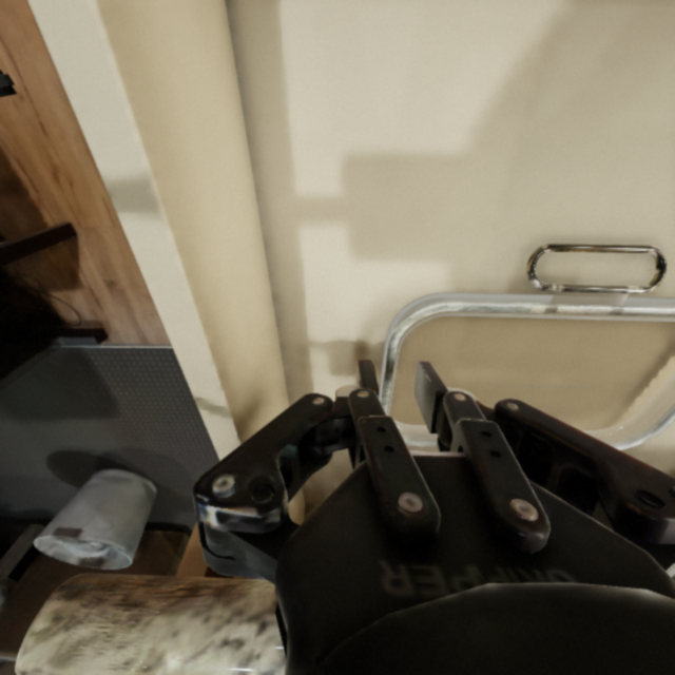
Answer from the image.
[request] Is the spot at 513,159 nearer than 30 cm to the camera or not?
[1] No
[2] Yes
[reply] 2
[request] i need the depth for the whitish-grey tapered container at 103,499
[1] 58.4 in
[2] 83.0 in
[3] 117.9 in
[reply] 1
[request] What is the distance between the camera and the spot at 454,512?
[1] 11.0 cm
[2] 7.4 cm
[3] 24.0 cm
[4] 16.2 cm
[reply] 2
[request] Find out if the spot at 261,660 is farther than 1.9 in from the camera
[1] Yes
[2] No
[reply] 1
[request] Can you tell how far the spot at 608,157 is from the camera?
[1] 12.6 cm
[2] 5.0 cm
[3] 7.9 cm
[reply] 1
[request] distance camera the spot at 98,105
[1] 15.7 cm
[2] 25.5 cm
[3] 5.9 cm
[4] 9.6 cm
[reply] 3
